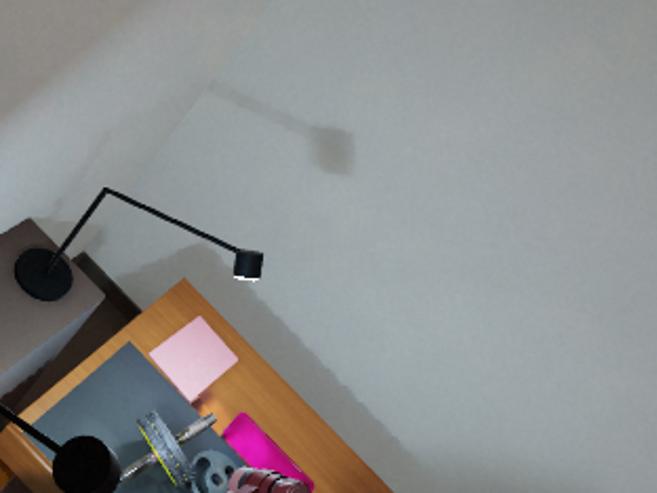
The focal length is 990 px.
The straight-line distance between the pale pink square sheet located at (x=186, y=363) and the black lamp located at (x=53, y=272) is thirty-eight centimetres.
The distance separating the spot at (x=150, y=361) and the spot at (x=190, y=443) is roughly twenty-two centimetres.
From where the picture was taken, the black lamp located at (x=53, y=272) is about two hundred thirty centimetres away.
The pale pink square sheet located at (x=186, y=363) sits two hundred thirty-seven centimetres from the camera.
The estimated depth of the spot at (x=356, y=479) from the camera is two hundred forty-nine centimetres.
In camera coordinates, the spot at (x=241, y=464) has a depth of two hundred thirty centimetres.
